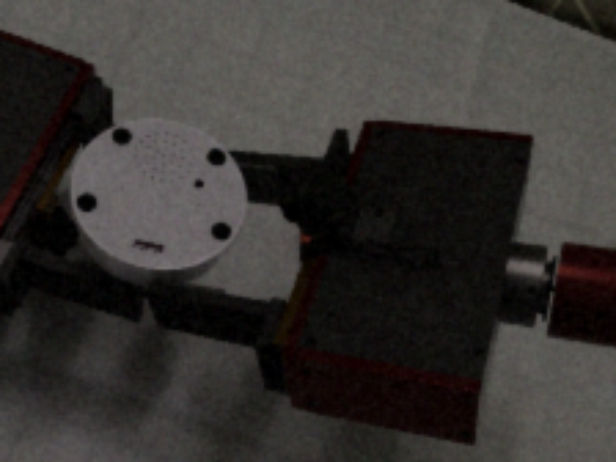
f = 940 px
Q1. What's the overall length of the white battery cover, in m?
A1. 0.05 m

